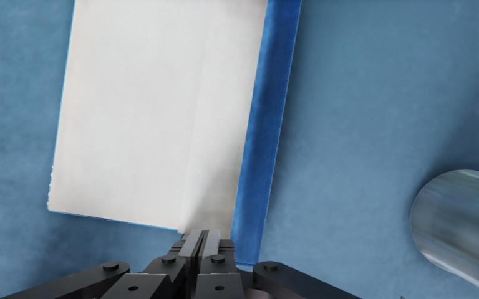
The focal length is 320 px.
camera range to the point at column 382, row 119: 207 millimeters
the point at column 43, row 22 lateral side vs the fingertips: Left
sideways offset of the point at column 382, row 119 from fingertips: 109 millimeters right
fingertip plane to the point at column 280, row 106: 25 millimeters
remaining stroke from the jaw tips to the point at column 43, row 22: 59 millimeters
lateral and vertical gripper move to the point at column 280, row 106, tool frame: 38 millimeters right, 72 millimeters up
